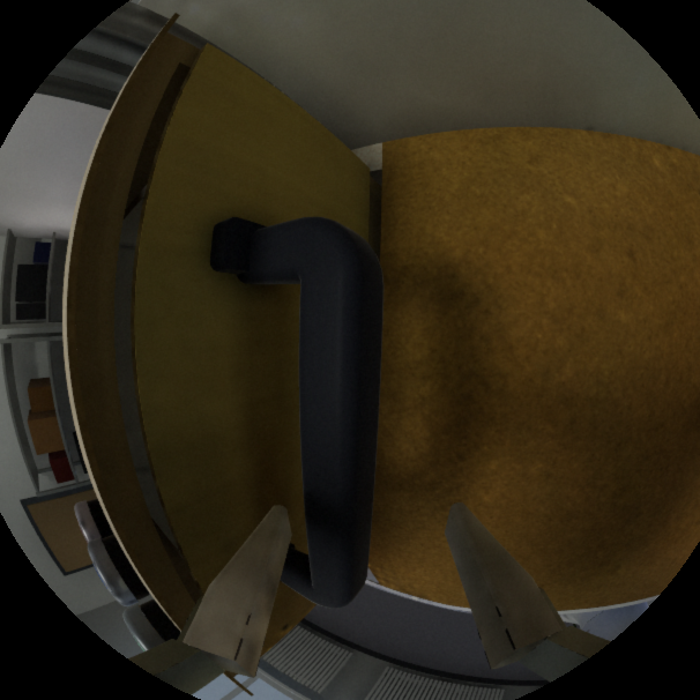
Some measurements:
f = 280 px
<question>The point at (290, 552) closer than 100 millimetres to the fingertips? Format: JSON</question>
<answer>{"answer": true}</answer>
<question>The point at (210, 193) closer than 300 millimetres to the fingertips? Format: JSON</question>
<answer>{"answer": true}</answer>
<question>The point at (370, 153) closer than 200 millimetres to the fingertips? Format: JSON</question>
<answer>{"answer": false}</answer>
